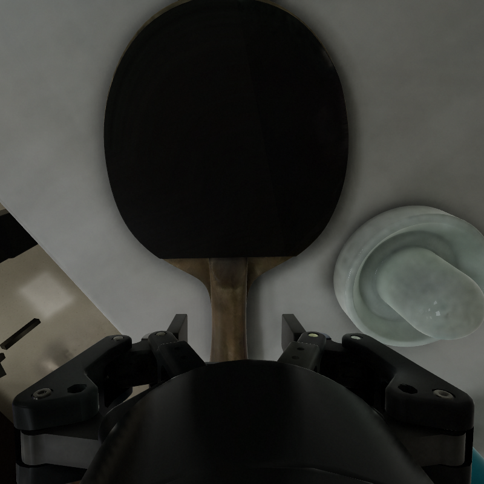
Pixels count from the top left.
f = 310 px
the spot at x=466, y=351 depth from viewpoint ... 25.6 cm
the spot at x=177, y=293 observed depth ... 24.0 cm
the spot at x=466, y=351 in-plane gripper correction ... right by 19.1 cm and down by 3.8 cm
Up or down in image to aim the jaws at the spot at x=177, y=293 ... up
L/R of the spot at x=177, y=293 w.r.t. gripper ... left
